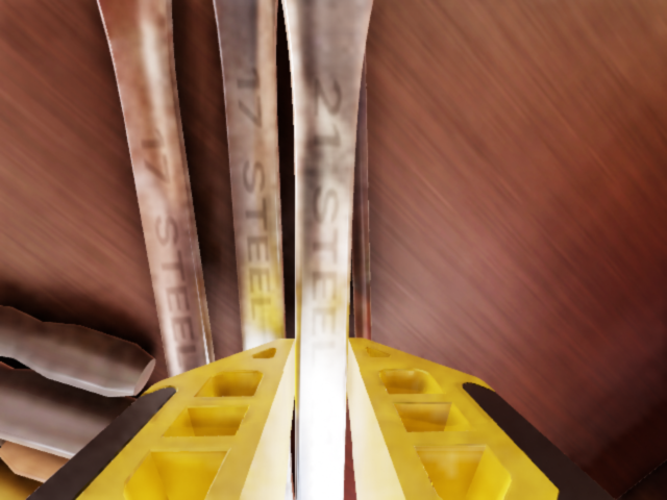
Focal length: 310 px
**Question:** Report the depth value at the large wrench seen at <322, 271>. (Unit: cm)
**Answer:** 8.0 centimetres

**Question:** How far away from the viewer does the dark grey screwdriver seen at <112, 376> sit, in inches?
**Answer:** 3.5 inches

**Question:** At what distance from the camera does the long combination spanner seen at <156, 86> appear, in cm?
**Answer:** 7.9 centimetres

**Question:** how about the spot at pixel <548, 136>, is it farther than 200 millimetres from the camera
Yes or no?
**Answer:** no

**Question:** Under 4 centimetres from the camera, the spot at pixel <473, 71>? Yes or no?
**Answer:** no

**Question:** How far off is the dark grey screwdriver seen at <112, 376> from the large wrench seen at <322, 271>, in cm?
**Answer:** 6.9 centimetres

